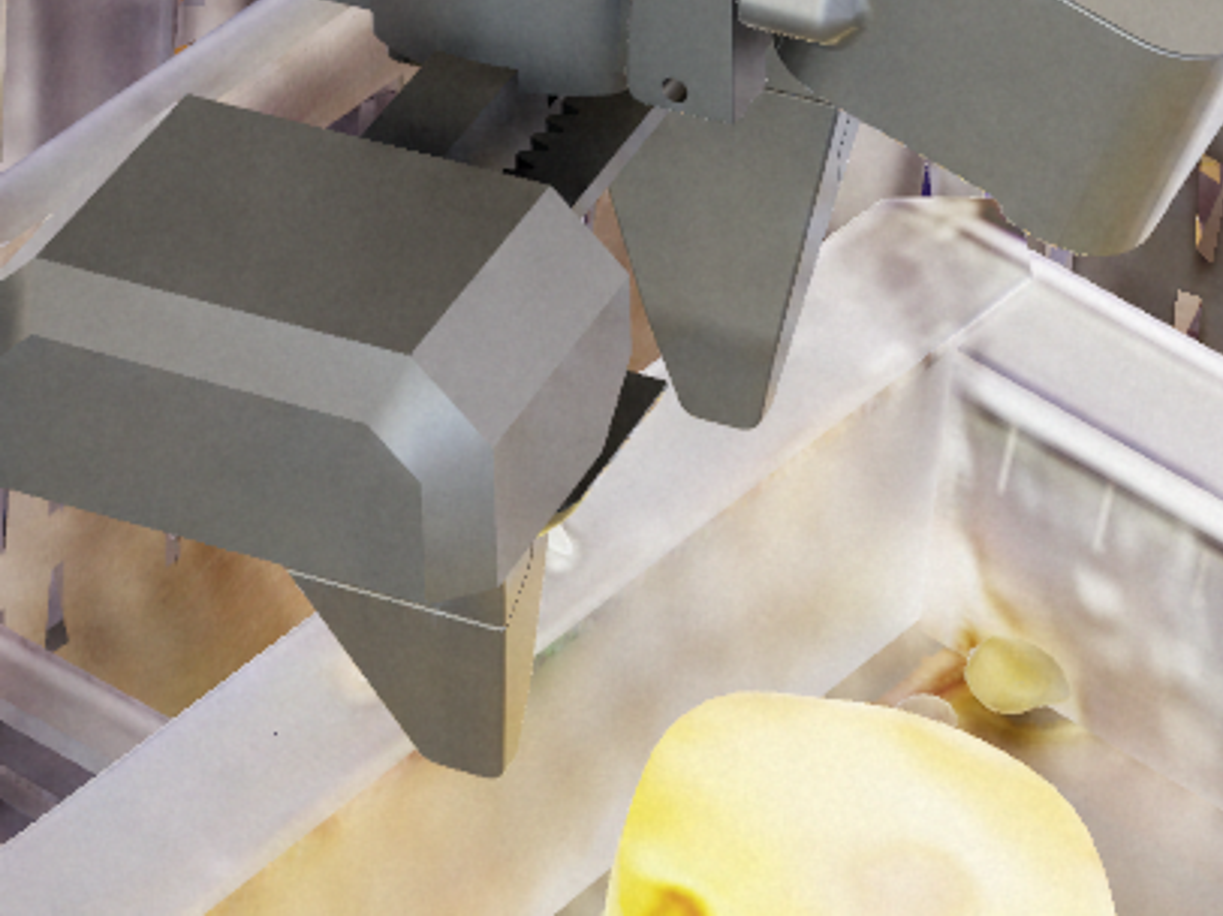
**How far should the jaws open to grab the fruit scrap located at column 1016, row 670?
(A) 1.6 in
(B) 0.5 in
(C) 0.9 in
(D) 2.9 in**
B

**what depth is the fruit scrap located at column 1016, row 670 at
(A) 47.5 in
(B) 33.0 in**
B

